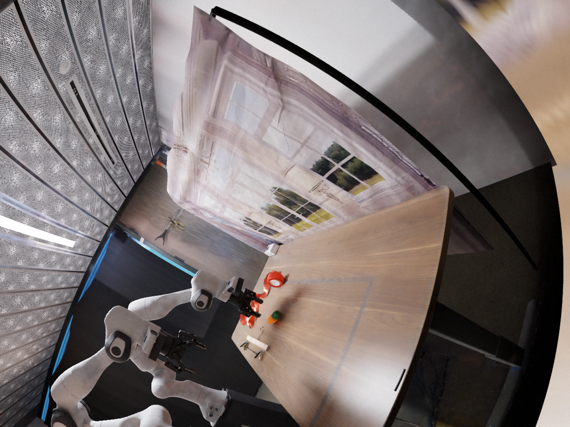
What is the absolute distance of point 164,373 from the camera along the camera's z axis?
1053mm

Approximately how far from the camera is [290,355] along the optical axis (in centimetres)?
87.0

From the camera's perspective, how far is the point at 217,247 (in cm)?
292.9

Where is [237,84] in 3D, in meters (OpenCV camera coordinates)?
(-0.128, -0.345, 0.640)

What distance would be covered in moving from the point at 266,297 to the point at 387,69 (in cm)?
139.0

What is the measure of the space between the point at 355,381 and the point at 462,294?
3.507 feet

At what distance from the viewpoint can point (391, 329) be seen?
0.53 metres

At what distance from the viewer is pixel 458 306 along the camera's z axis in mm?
1184

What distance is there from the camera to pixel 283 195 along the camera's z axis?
1098 millimetres

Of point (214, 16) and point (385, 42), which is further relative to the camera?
point (385, 42)

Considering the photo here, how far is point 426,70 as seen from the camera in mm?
977

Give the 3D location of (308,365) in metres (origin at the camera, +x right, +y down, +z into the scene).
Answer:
(0.075, 0.481, 0.735)

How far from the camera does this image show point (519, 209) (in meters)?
1.06

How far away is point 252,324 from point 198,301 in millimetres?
480

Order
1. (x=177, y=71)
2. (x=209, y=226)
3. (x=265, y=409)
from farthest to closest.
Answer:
(x=209, y=226), (x=177, y=71), (x=265, y=409)

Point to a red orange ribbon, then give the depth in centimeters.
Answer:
(275,279), 132.1 centimeters

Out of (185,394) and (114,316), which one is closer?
(114,316)

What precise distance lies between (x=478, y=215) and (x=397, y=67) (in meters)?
1.03
